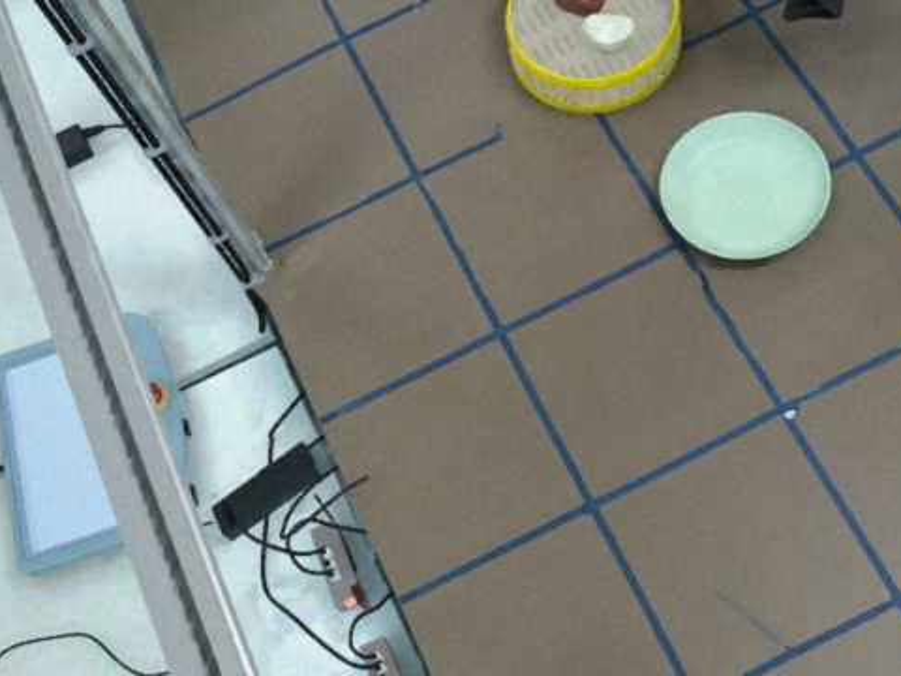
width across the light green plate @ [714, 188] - 0.20 m
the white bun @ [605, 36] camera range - 1.72 m
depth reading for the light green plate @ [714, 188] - 1.67 m
